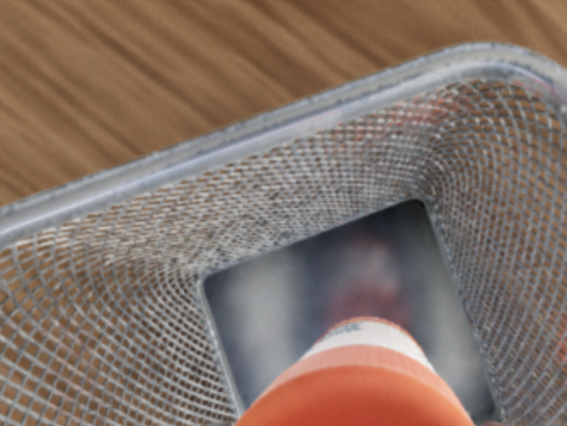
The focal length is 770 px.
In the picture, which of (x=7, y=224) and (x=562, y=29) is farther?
(x=562, y=29)

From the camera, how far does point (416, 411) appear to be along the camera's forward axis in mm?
66

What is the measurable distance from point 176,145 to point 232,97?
0.371 feet

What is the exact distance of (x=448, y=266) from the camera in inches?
8.08

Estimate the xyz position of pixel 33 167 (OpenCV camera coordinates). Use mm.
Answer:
(-69, -13, 224)

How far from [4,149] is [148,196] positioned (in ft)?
0.398

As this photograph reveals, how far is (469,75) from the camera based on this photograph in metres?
0.105

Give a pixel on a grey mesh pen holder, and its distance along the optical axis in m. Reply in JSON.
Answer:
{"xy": [358, 273], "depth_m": 0.211}

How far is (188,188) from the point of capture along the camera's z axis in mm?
122

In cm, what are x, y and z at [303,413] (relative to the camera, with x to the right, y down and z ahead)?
(0.2, 1.7, 6.7)

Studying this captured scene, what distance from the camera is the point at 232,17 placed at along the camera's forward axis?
0.218m

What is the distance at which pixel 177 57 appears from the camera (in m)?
0.220

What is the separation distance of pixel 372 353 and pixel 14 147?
171 mm

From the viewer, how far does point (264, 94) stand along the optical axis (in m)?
0.217

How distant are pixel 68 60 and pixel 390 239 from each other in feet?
0.339

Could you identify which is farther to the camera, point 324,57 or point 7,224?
point 324,57

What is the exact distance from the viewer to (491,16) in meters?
0.210
